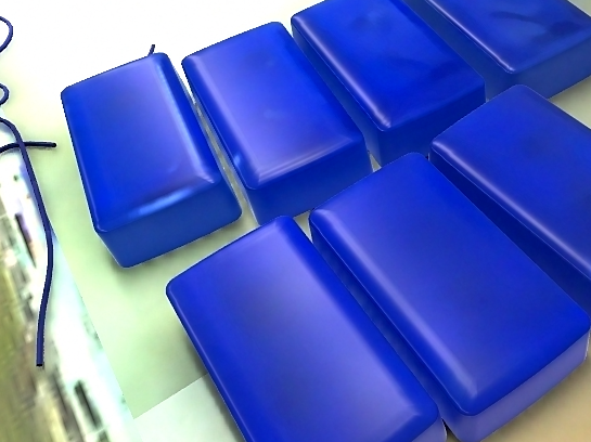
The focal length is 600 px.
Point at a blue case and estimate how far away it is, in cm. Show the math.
Pixel: (288, 363)
Endpoints: (233, 417), (374, 323)
Size in pixels = √((374 − 233)² + (417 − 323)²) = 169 px
True size ≈ 7.3 cm
Distance = focal length × true size / size in pixels = 600 × 7.3 / 169 = 25.9 cm
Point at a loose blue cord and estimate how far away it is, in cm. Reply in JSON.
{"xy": [42, 316], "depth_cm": 32.9}
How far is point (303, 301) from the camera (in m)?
0.28
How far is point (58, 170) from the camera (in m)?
0.40
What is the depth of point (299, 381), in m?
0.26
